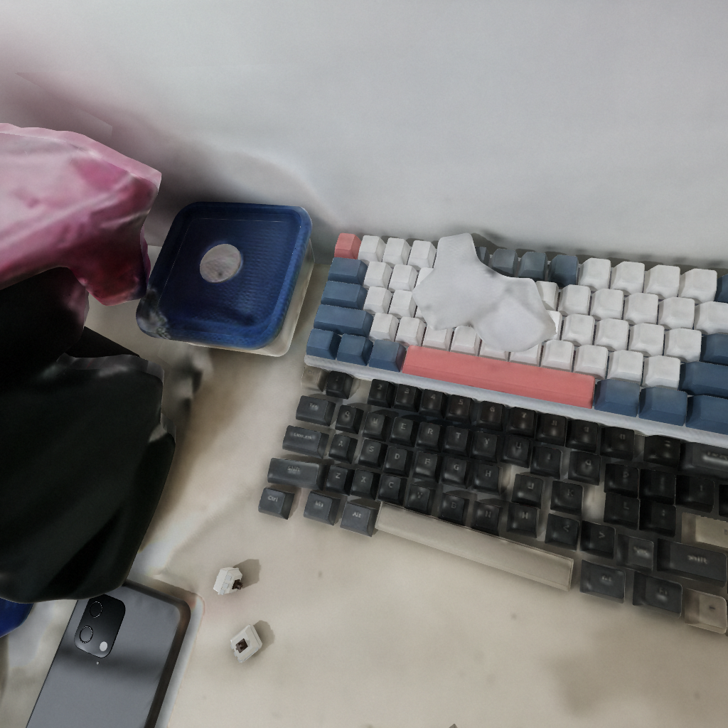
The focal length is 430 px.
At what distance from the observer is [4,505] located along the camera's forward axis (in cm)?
21.4

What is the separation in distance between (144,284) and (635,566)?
33.9cm

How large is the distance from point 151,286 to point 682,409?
36.1cm

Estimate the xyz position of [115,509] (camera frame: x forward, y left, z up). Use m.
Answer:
(0.286, 0.164, -0.096)

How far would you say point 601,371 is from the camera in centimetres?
25.9

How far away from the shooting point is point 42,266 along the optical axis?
0.725ft

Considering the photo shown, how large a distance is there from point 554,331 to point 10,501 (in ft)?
1.031

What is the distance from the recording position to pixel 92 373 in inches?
10.04

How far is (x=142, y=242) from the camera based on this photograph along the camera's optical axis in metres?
0.273

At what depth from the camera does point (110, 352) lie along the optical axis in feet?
1.069

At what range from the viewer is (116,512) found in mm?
287

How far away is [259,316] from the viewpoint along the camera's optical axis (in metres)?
0.300

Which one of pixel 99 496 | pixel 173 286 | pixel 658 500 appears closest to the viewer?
pixel 658 500

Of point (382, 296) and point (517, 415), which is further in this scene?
point (382, 296)

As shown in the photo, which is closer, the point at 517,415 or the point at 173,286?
the point at 517,415

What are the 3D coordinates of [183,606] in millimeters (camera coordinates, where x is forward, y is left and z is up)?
(283, 118, -159)

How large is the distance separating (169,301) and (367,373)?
0.518 ft
